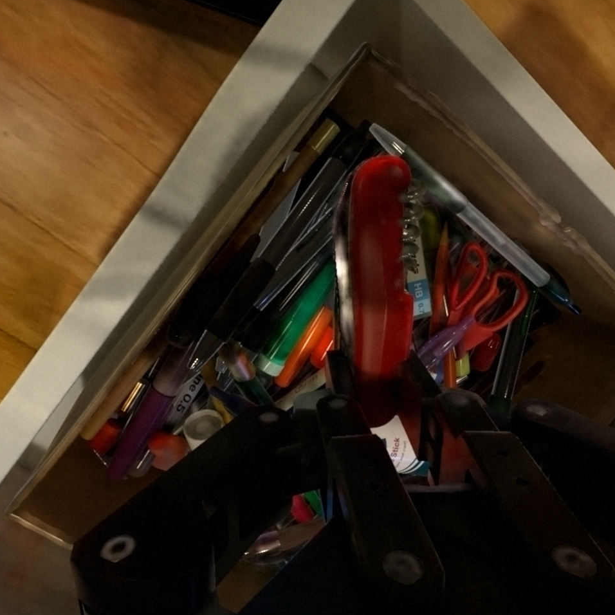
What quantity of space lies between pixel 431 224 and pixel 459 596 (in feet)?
0.638

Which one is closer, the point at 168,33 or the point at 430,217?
the point at 430,217

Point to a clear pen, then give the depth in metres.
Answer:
(444, 189), 0.208 metres

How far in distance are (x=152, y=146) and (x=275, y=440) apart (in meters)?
0.539

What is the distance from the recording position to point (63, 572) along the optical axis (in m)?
0.243

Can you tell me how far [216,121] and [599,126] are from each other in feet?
2.329

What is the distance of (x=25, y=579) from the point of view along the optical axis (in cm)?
22.6

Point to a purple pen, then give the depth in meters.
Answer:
[439, 345], 0.245 meters

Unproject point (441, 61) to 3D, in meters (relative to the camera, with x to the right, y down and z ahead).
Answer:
(0.050, -0.092, 0.177)

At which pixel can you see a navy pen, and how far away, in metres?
(232, 405), 0.217 metres

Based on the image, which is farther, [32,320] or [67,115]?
[32,320]

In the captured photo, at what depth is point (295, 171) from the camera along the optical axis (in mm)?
208

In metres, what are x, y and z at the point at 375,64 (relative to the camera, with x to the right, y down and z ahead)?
(0.025, -0.088, 0.171)

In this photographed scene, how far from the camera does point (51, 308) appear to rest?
1.938ft

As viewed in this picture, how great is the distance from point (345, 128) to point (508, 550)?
215 millimetres

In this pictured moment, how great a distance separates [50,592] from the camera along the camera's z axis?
9.03 inches

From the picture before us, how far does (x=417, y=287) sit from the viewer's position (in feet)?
0.789

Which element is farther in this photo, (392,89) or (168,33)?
(168,33)

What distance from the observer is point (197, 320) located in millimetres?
196

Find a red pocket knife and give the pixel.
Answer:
(373,348)

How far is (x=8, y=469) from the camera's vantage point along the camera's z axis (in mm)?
161
